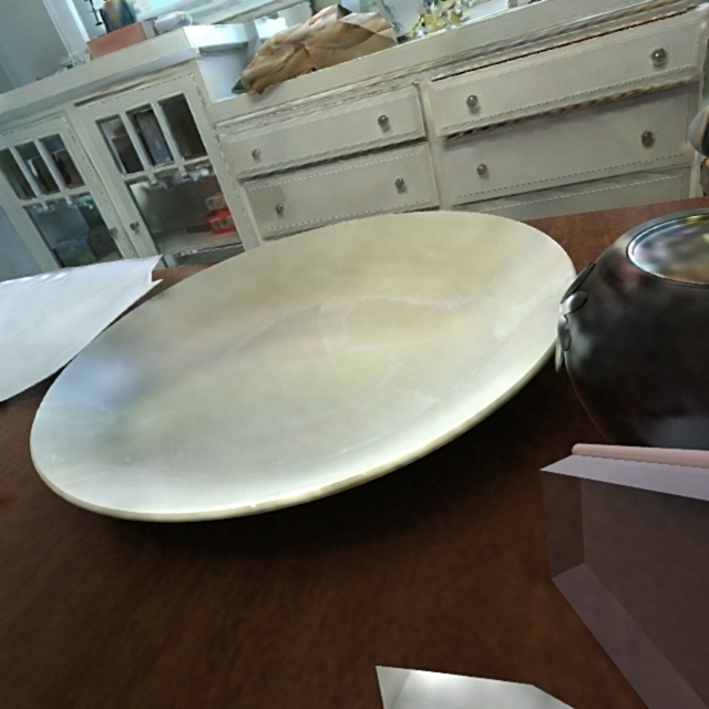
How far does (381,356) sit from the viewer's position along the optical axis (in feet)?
0.693

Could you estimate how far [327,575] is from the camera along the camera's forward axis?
5.37 inches

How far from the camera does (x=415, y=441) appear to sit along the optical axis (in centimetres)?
13.9

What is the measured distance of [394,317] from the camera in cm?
23.7

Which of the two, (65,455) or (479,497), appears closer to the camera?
(479,497)

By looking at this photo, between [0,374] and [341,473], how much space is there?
0.279 m

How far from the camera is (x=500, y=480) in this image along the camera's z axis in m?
0.148

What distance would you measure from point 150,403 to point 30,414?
0.291ft

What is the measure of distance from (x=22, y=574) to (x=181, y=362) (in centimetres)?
11.0

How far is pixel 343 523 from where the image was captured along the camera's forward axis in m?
0.150

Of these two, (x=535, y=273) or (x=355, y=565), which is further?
(x=535, y=273)

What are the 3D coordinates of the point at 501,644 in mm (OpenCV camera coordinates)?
(32, 63, 111)

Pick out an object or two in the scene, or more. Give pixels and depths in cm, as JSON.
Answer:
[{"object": "white plate", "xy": [315, 356], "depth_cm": 22.5}]

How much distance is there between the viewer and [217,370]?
0.783 ft

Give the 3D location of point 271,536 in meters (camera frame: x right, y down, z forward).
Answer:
(-0.025, 0.055, 0.153)

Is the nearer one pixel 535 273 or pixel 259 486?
pixel 259 486

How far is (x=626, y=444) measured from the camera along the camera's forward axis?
11.9 centimetres
